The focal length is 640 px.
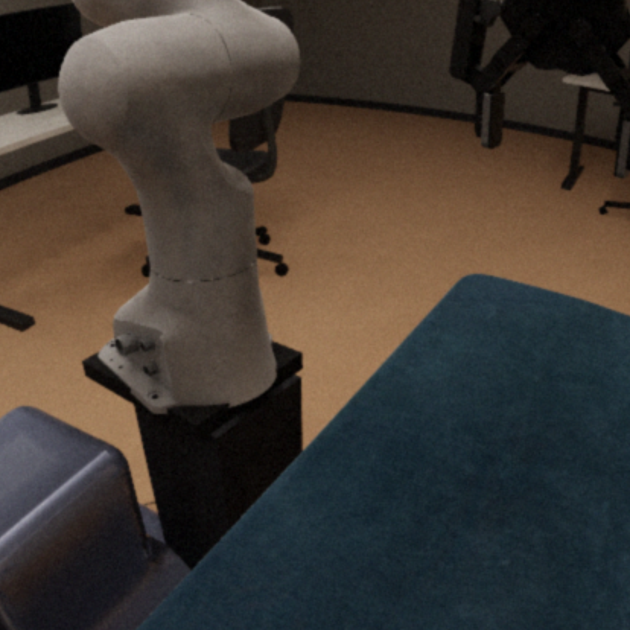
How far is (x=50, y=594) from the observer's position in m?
0.524

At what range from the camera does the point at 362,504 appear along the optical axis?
0.554m

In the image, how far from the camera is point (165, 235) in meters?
0.584

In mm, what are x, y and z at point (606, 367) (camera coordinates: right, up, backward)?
(369, -59, -753)

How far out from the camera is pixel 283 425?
2.418 ft

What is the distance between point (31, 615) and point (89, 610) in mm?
85

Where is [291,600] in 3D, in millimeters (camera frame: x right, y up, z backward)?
(-18, -220, -461)

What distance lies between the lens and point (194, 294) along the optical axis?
0.609m

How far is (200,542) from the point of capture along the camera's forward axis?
76.8 cm

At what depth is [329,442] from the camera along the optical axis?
631mm

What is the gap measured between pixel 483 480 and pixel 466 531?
0.234ft

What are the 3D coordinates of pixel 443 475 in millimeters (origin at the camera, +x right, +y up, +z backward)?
(123, -151, -586)

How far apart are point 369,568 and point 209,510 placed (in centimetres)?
28.3

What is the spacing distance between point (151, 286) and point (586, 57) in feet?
1.514

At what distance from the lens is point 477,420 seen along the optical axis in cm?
66.1

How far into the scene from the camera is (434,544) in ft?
1.676
